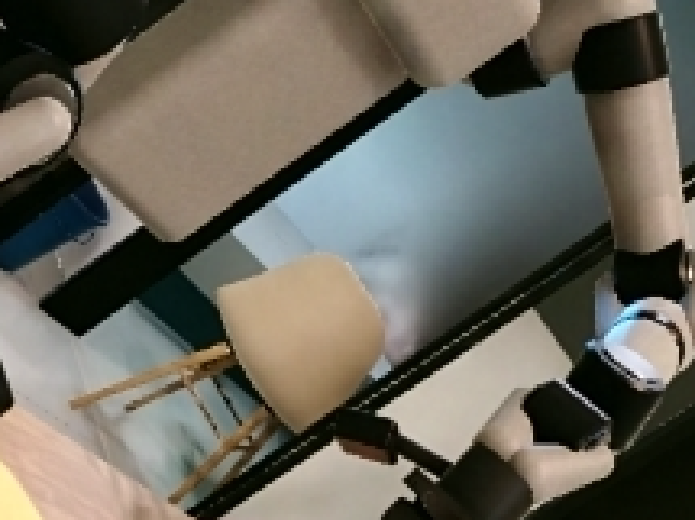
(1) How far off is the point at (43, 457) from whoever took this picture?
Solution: The depth is 834mm.
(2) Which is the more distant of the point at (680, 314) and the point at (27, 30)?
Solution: The point at (680, 314) is deeper.
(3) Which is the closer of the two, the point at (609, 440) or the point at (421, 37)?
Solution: The point at (609, 440) is the nearer one.
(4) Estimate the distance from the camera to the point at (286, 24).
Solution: 1009mm.
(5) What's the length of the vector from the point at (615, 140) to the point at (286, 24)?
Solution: Somewhere around 332mm.
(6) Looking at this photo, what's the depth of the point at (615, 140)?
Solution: 1127mm, roughly.
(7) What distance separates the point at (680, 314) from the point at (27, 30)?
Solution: Around 718mm.
